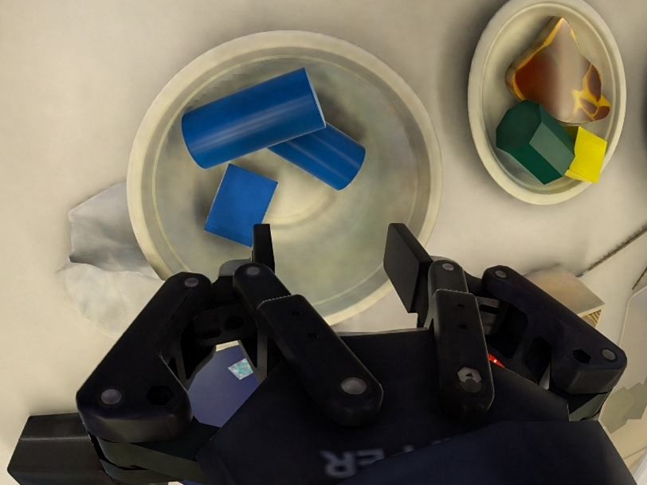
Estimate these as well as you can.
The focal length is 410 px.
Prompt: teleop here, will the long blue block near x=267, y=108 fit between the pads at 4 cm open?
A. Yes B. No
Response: A

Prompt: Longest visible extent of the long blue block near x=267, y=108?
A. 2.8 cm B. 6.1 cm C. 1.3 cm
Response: B

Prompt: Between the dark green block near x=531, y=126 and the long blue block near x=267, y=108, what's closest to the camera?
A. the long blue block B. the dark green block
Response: A

